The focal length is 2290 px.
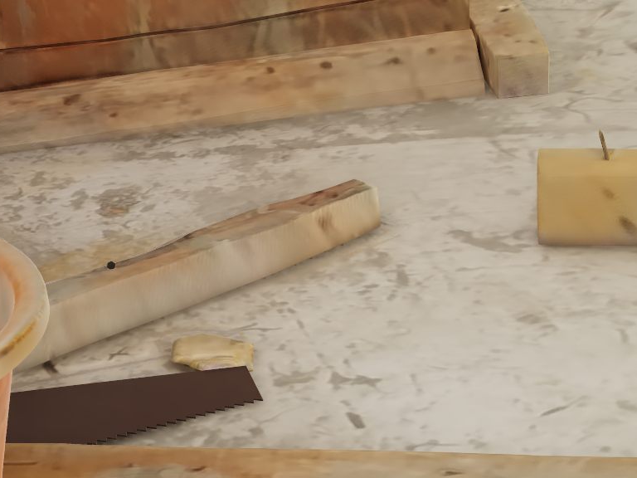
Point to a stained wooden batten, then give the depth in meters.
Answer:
(158,271), 1.499 meters

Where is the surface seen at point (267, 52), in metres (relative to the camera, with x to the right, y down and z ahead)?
(-0.041, -0.151, 1.857)

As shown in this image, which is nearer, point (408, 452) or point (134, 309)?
point (408, 452)

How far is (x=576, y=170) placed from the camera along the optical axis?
61.17 inches

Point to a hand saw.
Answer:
[152,406]

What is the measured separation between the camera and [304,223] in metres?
1.570

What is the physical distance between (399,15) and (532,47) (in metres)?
0.114

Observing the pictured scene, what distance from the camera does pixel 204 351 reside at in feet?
4.761

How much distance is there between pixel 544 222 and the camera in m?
1.570

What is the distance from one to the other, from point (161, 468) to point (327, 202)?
371 mm

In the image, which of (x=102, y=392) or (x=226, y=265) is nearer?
(x=102, y=392)

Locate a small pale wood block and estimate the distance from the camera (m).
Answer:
(202, 348), 1.453 m

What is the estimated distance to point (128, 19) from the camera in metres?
1.828

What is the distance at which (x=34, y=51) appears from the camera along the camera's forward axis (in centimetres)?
182.6

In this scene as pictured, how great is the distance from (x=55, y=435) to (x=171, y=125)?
49.7cm

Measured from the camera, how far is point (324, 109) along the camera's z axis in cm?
183.5

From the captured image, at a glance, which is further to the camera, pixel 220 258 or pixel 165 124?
pixel 165 124

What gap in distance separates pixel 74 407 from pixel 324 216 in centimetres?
26.9

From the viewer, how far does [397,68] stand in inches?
72.63

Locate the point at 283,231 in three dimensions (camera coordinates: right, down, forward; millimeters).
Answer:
(-24, -5, 1557)
